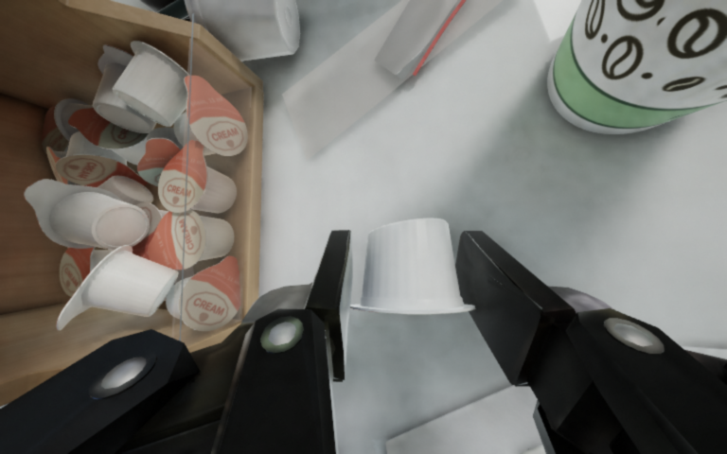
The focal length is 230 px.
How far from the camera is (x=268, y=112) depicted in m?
0.159

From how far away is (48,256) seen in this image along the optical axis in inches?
6.93

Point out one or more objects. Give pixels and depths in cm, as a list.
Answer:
- creamer cup [422,258]: 6.2 cm
- cream cup [144,295]: 11.3 cm
- small plastic bag [371,63]: 13.3 cm

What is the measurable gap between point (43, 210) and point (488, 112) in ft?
0.743

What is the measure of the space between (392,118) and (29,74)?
22.1cm

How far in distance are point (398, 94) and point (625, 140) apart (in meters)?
0.108

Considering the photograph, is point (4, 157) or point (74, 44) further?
point (4, 157)

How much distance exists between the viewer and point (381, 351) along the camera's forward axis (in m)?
0.129

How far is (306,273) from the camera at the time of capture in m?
0.145

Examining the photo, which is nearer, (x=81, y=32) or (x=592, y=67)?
(x=592, y=67)

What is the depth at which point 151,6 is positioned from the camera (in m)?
0.179

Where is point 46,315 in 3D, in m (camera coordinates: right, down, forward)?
(-0.214, 0.060, 0.155)

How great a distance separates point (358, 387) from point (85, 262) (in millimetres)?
195

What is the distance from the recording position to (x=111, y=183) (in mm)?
151

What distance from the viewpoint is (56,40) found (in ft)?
0.380

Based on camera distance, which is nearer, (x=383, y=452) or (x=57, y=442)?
(x=57, y=442)

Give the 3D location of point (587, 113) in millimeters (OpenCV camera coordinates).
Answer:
(94, -47, 96)

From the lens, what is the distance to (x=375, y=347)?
130mm
